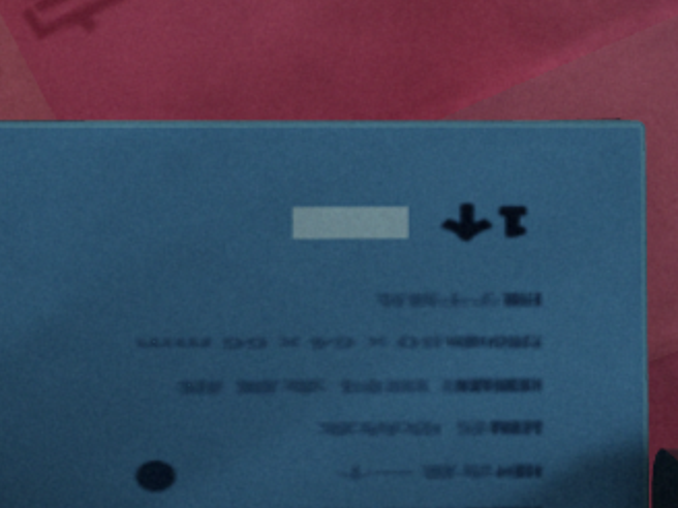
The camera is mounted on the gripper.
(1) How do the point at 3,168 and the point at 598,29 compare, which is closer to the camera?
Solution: point at 3,168
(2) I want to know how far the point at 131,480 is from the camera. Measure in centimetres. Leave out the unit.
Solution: 12.2
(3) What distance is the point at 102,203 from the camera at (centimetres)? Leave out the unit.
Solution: 12.1
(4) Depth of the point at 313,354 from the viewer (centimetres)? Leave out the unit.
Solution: 12.2
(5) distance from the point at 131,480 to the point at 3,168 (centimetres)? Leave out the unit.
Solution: 3.5
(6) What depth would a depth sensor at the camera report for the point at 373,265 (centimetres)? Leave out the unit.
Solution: 12.1
